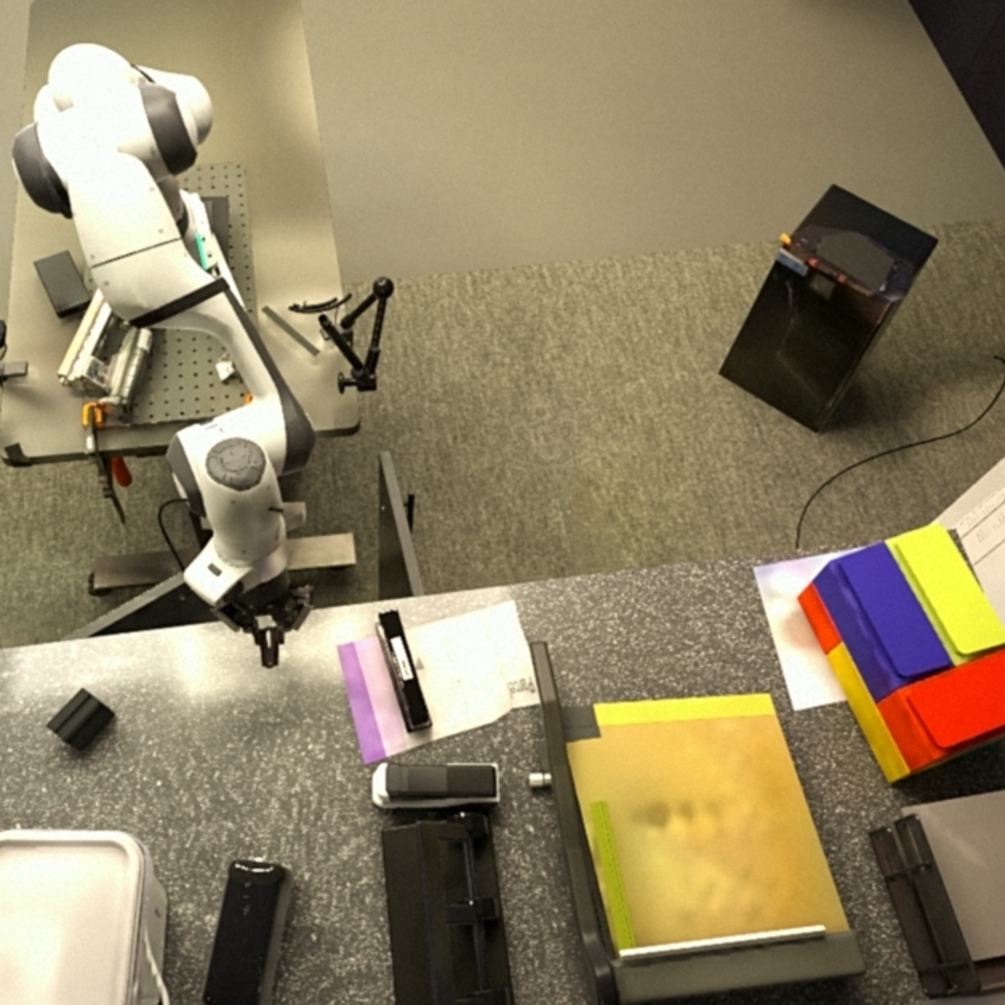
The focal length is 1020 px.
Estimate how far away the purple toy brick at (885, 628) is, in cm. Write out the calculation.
Real size ≈ 18.5 cm
Edges: (847, 554), (914, 683)
Apparent size = sqrt((914 - 847)^2 + (683 - 554)^2) = 145 px
Distance from the camera = focal length * real size / apparent size = 1020 * 18.5 / 145 = 130.1 cm
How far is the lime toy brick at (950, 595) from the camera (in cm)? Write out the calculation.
Real size ≈ 18.5 cm
Edges: (915, 530), (984, 657)
Apparent size = sqrt((984 - 915)^2 + (657 - 530)^2) = 145 px
Distance from the camera = focal length * real size / apparent size = 1020 * 18.5 / 145 = 130.1 cm
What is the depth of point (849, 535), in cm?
251.7
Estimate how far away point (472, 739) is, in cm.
140.0
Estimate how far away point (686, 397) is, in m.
2.702
